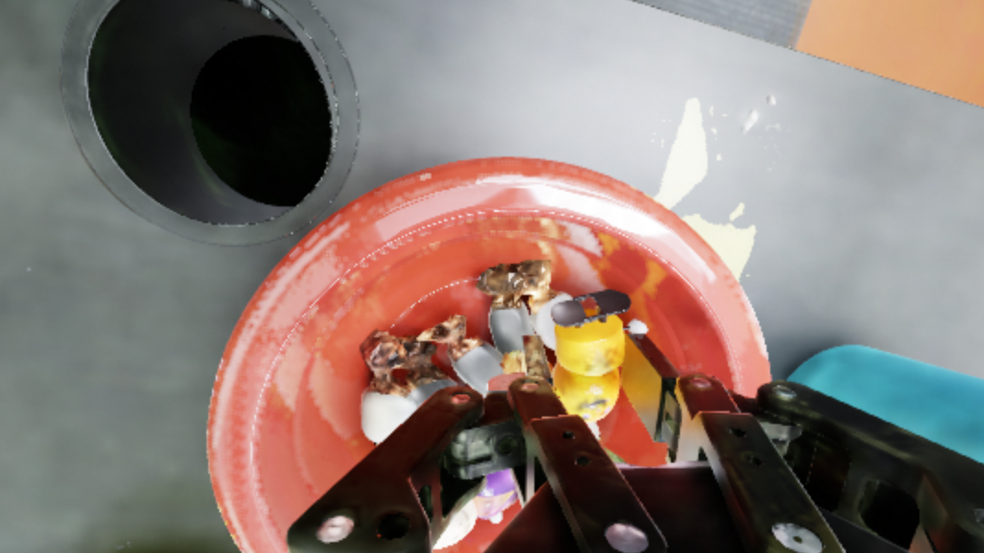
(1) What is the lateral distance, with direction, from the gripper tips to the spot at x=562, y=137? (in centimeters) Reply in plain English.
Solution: 0.8 centimeters left, more or less.
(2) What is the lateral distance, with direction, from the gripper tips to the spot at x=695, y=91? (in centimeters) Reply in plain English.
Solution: 4.0 centimeters right, more or less.
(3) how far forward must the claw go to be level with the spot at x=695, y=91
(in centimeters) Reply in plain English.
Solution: 3.2 centimeters.
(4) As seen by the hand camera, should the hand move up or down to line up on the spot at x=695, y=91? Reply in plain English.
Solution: The answer is up.
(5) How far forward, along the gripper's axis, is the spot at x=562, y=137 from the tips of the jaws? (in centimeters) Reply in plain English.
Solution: Around 2.4 centimeters forward.
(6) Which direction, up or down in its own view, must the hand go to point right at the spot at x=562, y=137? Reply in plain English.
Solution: Up, in the image.
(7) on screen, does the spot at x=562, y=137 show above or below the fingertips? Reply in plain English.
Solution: The spot at x=562, y=137 appears above the fingertips in the photo.
